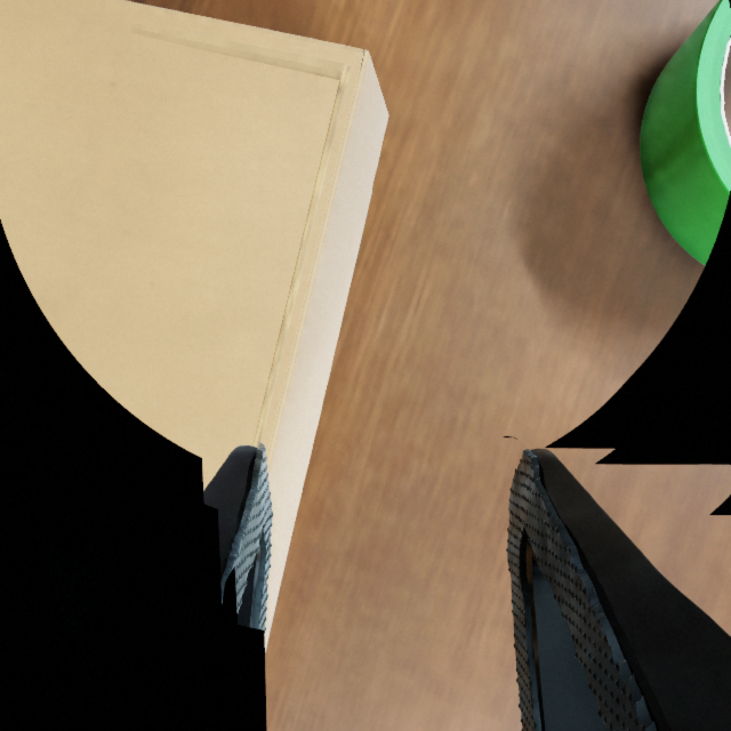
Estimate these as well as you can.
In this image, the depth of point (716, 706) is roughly 6.2cm.
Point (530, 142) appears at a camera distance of 25.0cm.
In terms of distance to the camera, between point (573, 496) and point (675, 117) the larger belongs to point (675, 117).
